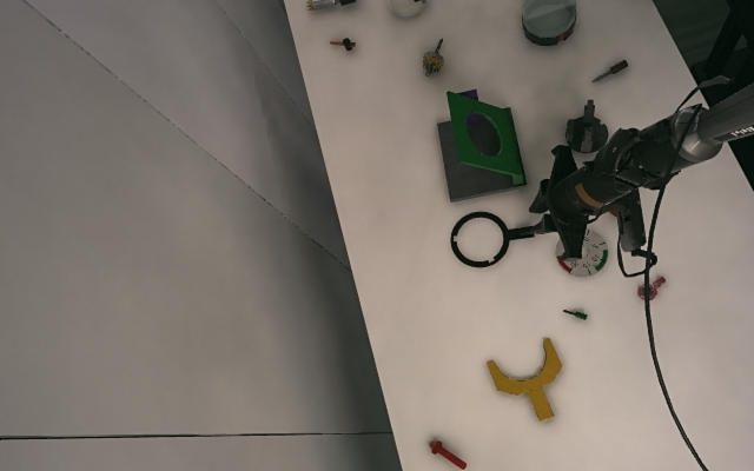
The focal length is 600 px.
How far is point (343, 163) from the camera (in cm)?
106.4
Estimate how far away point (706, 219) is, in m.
0.89
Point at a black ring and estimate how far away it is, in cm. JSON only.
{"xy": [507, 234], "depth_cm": 95.1}
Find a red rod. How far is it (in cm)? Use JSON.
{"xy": [457, 462], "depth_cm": 84.4}
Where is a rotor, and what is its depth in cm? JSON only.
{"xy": [437, 62], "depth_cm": 104.9}
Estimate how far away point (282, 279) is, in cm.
98.1
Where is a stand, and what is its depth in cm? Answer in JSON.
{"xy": [477, 173], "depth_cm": 98.2}
